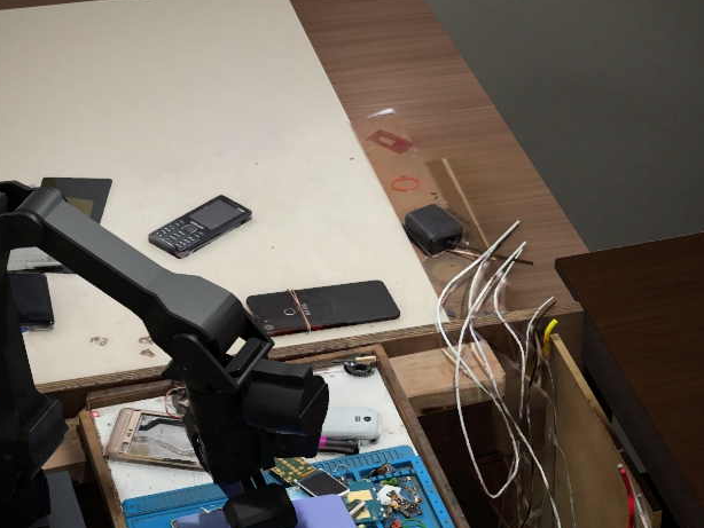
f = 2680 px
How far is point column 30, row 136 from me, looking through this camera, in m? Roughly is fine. 3.3 metres
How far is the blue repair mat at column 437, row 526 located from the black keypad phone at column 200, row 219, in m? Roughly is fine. 0.6 metres
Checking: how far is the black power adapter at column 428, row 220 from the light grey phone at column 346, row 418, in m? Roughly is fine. 0.4 metres
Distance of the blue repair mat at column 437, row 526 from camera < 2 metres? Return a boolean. false
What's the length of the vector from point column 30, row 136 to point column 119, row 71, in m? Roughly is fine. 0.2 metres
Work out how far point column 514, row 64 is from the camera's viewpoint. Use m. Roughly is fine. 4.0 metres
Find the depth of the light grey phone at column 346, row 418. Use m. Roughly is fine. 2.8 metres
